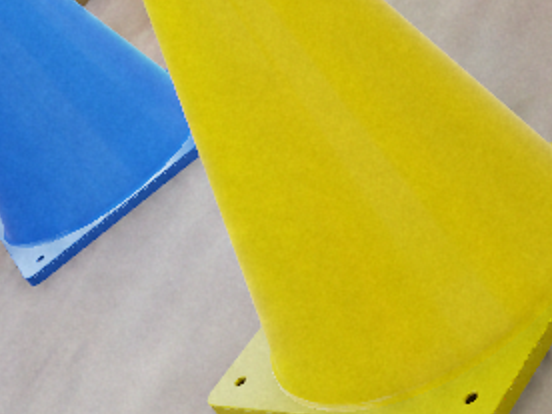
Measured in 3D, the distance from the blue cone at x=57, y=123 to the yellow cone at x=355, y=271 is 29.2 centimetres.
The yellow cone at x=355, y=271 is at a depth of 41.6 centimetres.
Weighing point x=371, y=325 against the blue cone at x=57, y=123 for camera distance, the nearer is point x=371, y=325.
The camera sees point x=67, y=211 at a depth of 68.3 centimetres.
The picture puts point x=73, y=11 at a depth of 69.1 centimetres.
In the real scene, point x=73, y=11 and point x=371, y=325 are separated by 32.4 centimetres, point to point.
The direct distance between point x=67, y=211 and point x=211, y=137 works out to 27.4 centimetres.
